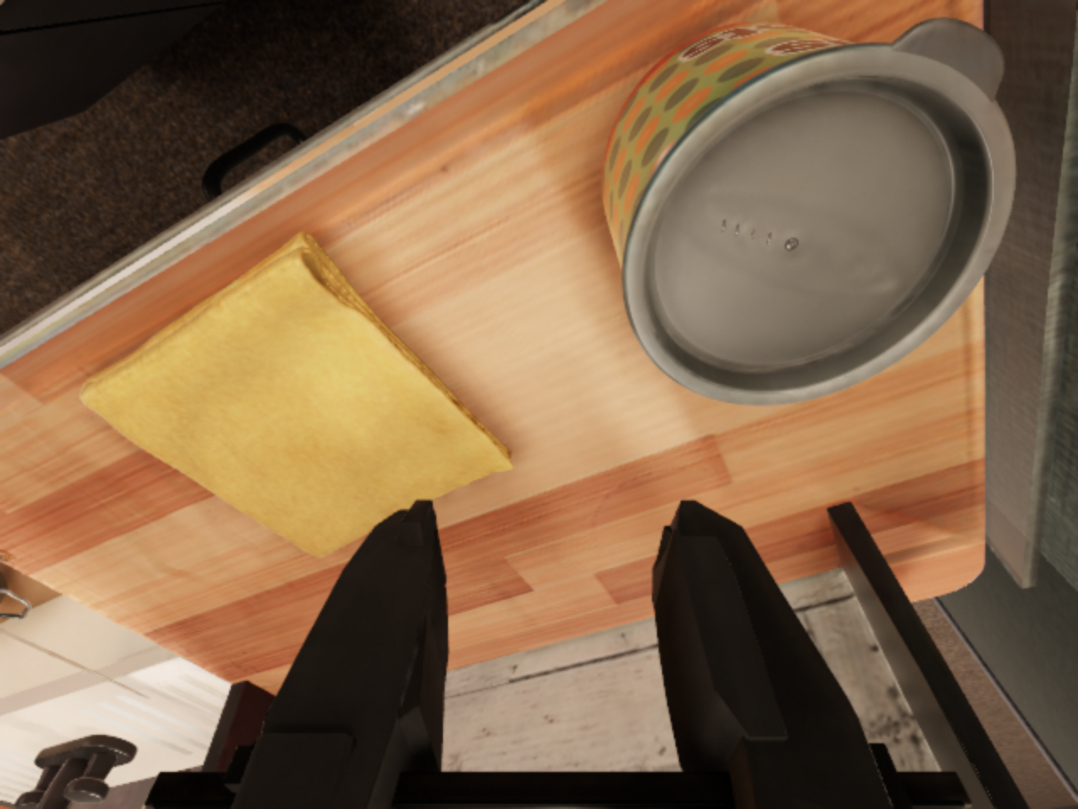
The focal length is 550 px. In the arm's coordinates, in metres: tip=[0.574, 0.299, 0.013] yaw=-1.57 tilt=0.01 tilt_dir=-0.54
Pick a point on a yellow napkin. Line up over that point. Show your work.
Yellow napkin: pixel (265, 368)
Where the gripper would land: (546, 307)
Error right in the image ≈ -0.085 m
Error up in the image ≈ -0.014 m
Image right, in the arm's axes = (cos(yaw), sin(yaw)) = (cos(-1.57), sin(-1.57)) = (0.001, -1.000)
Image up, in the arm's axes = (-sin(yaw), cos(yaw)) = (1.000, 0.001)
Move = error right · image right + error up · image up = -0.085 · (0.001, -1.000) + (-0.014) · (1.000, 0.001) = (-0.014, 0.085) m
New position = tip + move = (0.574, 0.299) + (-0.014, 0.085) = (0.560, 0.384) m
Length of the move = √((-0.014)² + 0.085²) = 0.086 m
Lined up before moving (within 0.02 m)? 0.086 ≥ 0.02, so no
